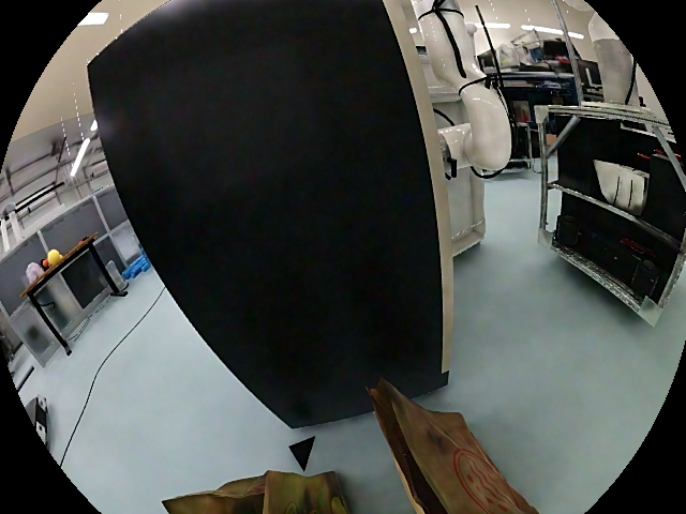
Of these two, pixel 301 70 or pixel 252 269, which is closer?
pixel 301 70

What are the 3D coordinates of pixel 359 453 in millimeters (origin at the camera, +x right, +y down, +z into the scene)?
(36, 426, 406)

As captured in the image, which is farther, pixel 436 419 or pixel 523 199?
pixel 523 199

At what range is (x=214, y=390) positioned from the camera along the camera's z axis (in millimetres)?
641

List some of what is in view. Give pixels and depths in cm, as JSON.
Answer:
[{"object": "black triangle", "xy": [301, 448], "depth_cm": 43.2}, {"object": "brown paper bag", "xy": [459, 462], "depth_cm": 20.0}]

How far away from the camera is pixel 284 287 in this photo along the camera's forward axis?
0.30 metres

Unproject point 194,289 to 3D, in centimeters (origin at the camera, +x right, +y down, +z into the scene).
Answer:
(-19.7, 4.3, 27.9)

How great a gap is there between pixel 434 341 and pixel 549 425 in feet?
1.20

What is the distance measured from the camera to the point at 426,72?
1.940ft

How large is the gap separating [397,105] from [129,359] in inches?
60.33

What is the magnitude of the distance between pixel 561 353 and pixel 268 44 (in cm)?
83.2

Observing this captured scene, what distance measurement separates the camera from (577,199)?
541 mm

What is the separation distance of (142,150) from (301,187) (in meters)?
0.20

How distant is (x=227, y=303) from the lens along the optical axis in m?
0.29

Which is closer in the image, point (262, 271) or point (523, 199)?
point (262, 271)

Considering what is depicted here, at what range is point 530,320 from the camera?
547 millimetres

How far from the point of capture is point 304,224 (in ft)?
0.87

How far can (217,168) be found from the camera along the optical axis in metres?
0.22
